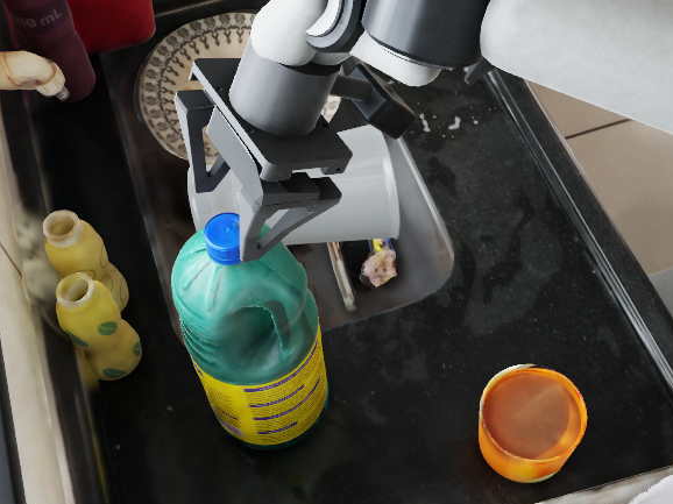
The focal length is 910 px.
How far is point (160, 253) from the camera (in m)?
1.094
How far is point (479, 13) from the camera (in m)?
0.428
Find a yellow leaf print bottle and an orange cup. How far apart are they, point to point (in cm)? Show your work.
Yellow leaf print bottle: at (82, 310), depth ~ 79.9 cm
Orange cup: at (526, 416), depth ~ 80.7 cm
Offset in the image plane ~ 40.2 cm
Depth offset = 80.7 - 79.9 = 0.8 cm
Total distance = sqrt(offset in the image plane**2 + depth offset**2) = sqrt(40.2**2 + 0.8**2) = 40.2 cm
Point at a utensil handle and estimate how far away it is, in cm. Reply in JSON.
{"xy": [338, 258], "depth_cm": 113.1}
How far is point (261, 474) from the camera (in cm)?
84.7
